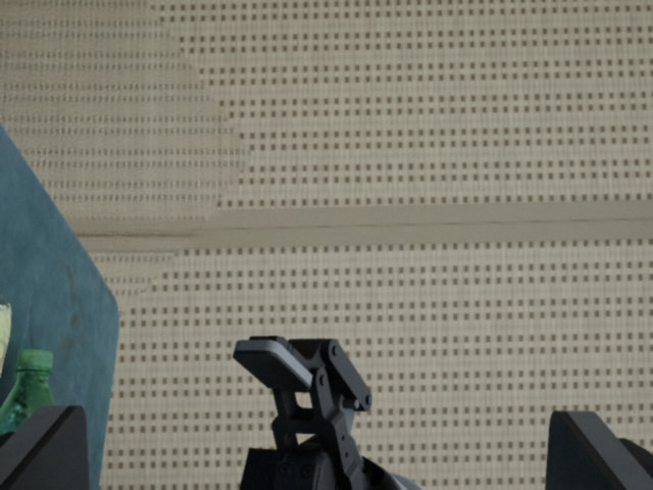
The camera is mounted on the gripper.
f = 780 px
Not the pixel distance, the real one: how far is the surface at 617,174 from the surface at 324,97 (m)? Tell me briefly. Going straight from the surface at 617,174 to the surface at 324,97 covers 0.54 m.
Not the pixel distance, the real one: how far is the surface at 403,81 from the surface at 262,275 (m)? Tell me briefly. Going straight from the surface at 403,81 to the surface at 262,275 covers 0.43 m.
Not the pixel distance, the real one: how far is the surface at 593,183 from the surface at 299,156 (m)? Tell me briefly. Going straight from the surface at 593,183 to the surface at 299,156 covers 0.52 m.
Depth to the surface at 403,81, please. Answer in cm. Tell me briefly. The camera sees the surface at 403,81 at a depth of 141 cm.
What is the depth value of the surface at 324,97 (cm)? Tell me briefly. The camera sees the surface at 324,97 at a depth of 141 cm.
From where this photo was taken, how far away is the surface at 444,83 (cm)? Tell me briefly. The distance between the lens and the surface at 444,83 is 141 cm.
